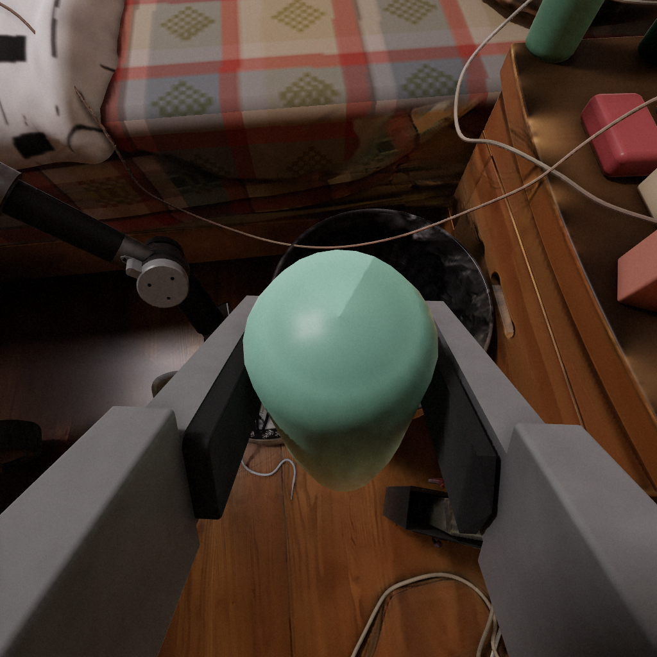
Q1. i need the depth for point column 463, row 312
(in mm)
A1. 515

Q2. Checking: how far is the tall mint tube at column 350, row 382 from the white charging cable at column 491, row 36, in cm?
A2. 54.7

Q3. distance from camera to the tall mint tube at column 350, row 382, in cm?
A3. 4.1

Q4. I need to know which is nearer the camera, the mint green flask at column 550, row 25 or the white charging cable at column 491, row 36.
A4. mint green flask

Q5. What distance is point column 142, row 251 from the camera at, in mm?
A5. 401

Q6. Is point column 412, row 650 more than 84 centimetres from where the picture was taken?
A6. No

